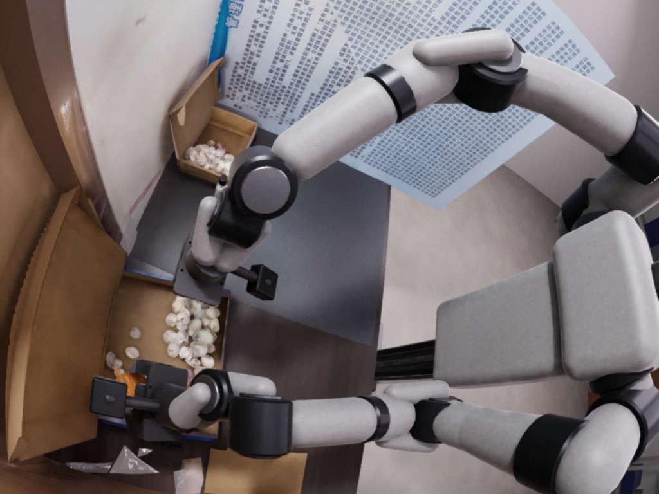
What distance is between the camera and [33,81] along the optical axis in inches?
5.80

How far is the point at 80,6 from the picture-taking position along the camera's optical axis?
0.142m

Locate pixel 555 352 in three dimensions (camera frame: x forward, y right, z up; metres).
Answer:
(0.328, 0.293, -0.136)

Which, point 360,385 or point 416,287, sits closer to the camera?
point 360,385

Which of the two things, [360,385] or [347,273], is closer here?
[360,385]

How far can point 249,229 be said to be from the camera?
32.6 centimetres

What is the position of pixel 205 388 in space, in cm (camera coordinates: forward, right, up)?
(28.2, -12.4, -14.2)

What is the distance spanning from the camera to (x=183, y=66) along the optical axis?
1.483 ft

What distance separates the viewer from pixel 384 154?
2.483 feet

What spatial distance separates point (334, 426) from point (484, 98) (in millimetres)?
390

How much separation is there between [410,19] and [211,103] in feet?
1.497

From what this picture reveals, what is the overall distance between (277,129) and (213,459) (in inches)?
28.52

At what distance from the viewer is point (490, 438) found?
292mm

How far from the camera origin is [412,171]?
786 mm

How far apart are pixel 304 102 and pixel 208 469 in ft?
2.479

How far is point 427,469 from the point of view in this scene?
4.362 feet

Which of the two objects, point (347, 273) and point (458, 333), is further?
point (347, 273)
